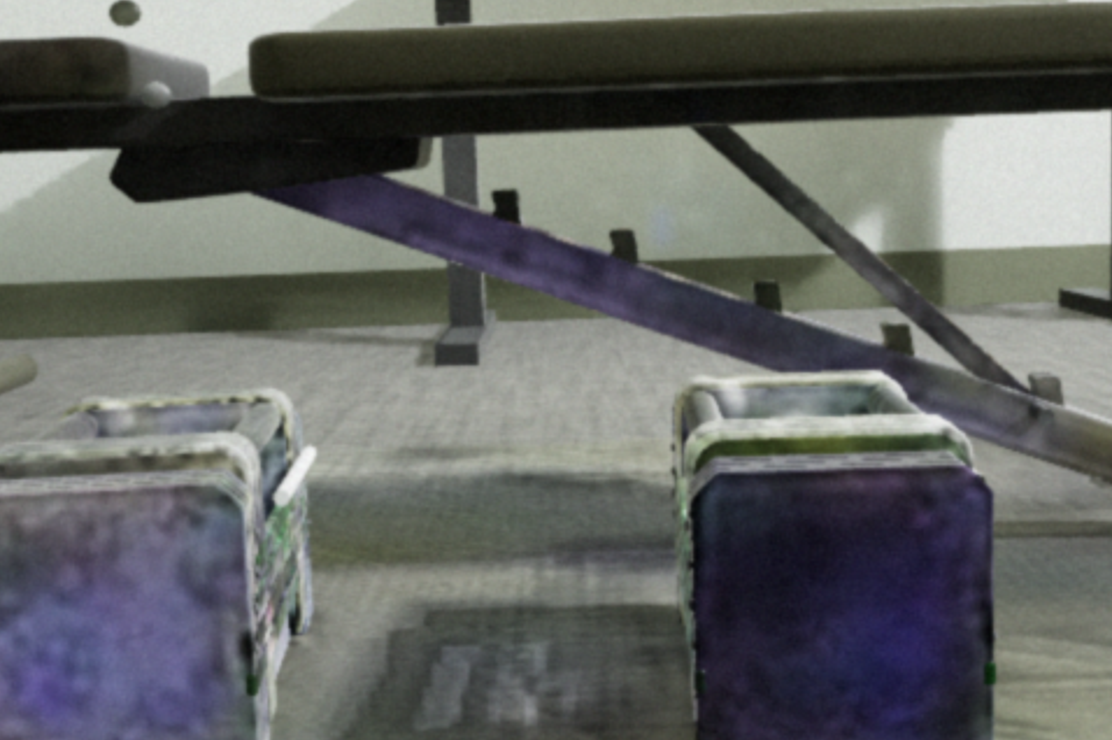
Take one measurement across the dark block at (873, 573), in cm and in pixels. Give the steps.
Real size ≈ 15.6 cm
Edge pixels: (677, 580), (993, 570)
Apparent size = √((993 − 677)² + (580 − 570)²) = 316 px
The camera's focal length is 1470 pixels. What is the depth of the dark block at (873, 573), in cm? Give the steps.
Distance = focal length × real size / apparent size = 1470 × 15.6 / 316 = 72.6 cm
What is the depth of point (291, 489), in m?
0.80
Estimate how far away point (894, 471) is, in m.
0.69
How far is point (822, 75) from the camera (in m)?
1.01
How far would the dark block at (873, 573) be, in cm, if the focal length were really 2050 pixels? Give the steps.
Distance = focal length × real size / apparent size = 2050 × 15.6 / 316 = 101.2 cm
